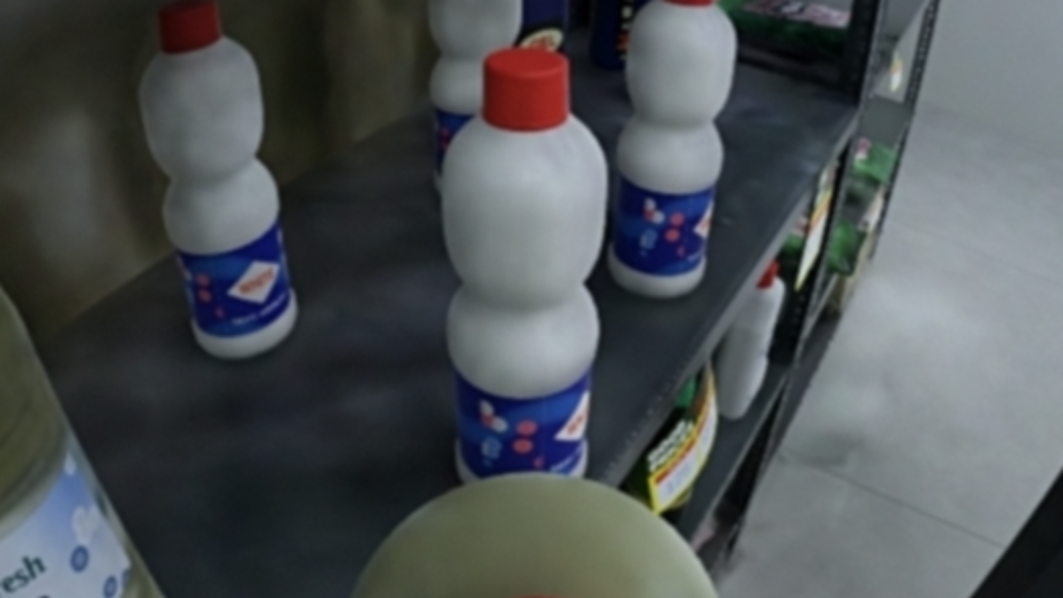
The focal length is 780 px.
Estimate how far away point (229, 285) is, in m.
0.424
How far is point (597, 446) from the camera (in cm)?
41.5
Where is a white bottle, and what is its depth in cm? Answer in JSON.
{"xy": [512, 279], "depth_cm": 28.6}
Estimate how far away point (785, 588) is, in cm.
131.2
